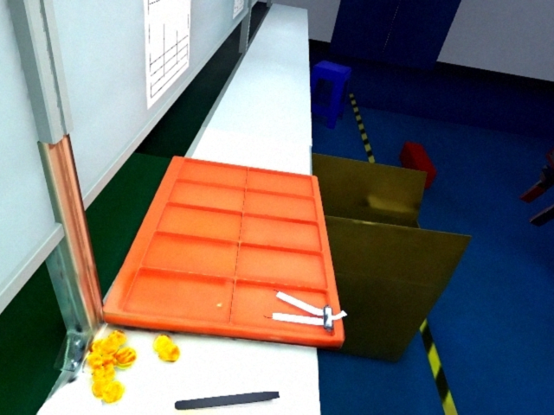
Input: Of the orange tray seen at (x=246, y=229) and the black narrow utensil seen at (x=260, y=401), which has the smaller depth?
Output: black narrow utensil
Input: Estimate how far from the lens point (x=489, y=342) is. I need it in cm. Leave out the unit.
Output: 166.3
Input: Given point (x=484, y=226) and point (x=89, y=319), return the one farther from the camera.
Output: point (x=484, y=226)
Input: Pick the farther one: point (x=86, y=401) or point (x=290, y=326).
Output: point (x=290, y=326)
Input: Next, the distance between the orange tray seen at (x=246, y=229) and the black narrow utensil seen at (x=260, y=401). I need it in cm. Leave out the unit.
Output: 35.7
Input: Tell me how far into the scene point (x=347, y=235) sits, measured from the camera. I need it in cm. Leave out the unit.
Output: 112.9
